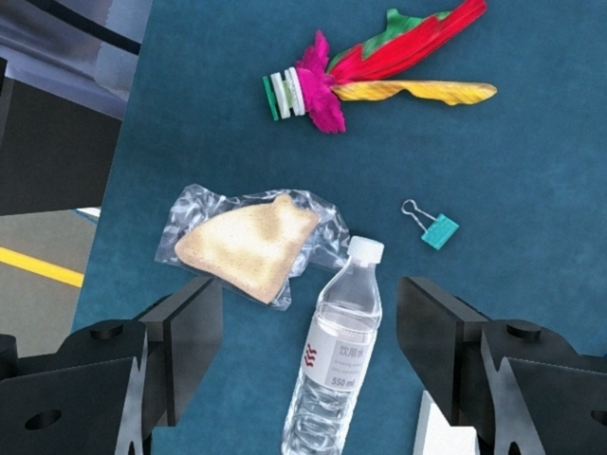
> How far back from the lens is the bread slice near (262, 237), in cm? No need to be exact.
31 cm.
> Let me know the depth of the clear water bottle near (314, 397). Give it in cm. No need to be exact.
29 cm.
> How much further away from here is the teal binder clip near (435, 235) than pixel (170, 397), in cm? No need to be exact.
27 cm.
